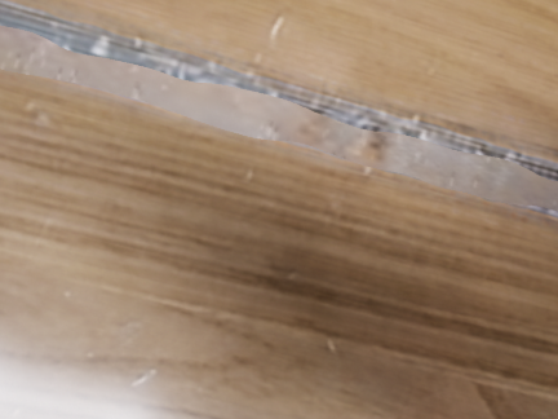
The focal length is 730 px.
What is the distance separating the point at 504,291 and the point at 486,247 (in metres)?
0.02

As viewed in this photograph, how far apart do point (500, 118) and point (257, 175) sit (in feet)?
0.32

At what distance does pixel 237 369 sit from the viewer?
0.26m

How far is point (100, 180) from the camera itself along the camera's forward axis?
260 millimetres

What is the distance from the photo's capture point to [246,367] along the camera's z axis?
0.26 m

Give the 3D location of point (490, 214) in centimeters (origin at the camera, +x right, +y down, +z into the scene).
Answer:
(8.0, 0.2, 27.5)

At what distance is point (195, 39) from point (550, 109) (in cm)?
13.8

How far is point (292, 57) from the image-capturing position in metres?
0.27

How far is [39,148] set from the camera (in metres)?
0.26

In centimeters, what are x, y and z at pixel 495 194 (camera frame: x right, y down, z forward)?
(8.3, -0.6, 27.6)

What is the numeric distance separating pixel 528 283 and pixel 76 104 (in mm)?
179

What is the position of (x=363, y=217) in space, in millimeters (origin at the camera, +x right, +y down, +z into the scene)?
(31, 3, 270)

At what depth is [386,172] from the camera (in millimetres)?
271

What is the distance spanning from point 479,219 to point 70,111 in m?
0.15

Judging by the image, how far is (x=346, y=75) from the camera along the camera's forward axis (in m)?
0.27

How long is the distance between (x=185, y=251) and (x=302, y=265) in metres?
0.04

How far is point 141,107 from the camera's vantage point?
0.26m

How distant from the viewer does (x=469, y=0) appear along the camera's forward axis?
279 millimetres
